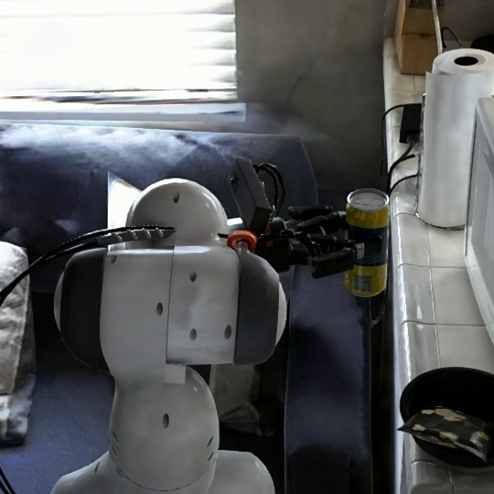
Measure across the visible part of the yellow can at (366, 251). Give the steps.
Real span ≈ 15.0 cm
Edges: (365, 297), (368, 188)
Span in pixels = √((368 - 365)² + (297 - 188)²) = 109 px
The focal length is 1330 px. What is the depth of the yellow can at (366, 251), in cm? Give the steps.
Depth = focal length × real span / span in pixels = 1330 × 15.0 / 109 = 183.0 cm
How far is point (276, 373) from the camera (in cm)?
274.3
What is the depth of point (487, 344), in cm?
200.5
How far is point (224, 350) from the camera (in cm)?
123.9
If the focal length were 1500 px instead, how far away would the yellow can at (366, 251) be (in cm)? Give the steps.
Depth = focal length × real span / span in pixels = 1500 × 15.0 / 109 = 206.4 cm
